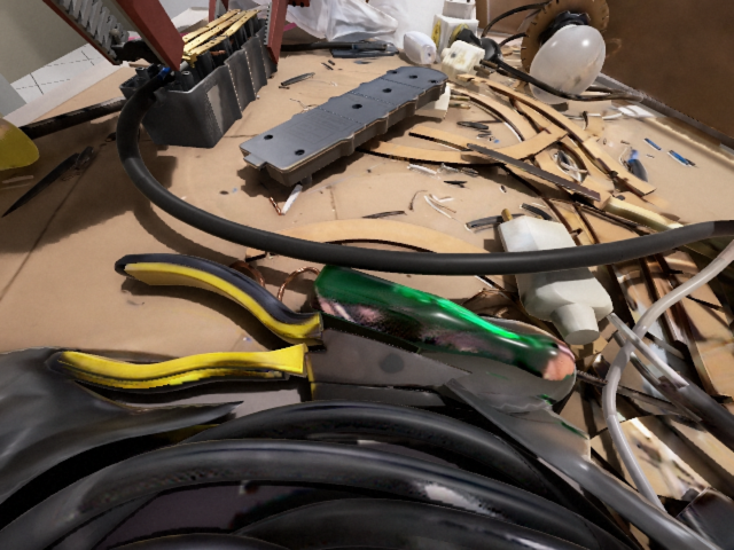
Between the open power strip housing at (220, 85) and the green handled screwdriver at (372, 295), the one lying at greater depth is the open power strip housing.
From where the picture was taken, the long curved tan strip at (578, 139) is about 20.9 cm away.
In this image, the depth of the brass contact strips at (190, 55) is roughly 16.9 cm.
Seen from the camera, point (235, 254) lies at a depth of 13.3 cm.
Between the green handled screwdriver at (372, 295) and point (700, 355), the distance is 12.6 cm.
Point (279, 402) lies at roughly 9.9 cm from the camera.
